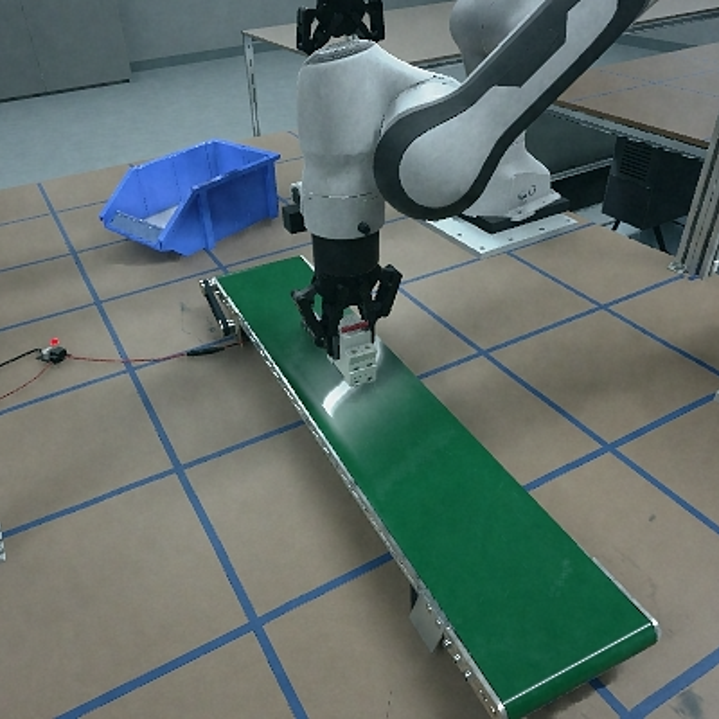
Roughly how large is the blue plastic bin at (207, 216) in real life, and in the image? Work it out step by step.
Actual span ≈ 35.7 cm
Opposite edges: (111, 229), (274, 171)
Span in pixels = √((274 − 111)² + (229 − 171)²) = 173 px
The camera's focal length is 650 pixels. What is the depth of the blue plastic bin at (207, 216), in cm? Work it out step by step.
Depth = focal length × actual span ÷ span in pixels = 650 × 35.7 ÷ 173 = 134.1 cm
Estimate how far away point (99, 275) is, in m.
1.242
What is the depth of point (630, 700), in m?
0.560
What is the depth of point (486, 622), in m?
0.549
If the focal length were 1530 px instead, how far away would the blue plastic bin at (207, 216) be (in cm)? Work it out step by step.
Depth = focal length × actual span ÷ span in pixels = 1530 × 35.7 ÷ 173 = 315.7 cm
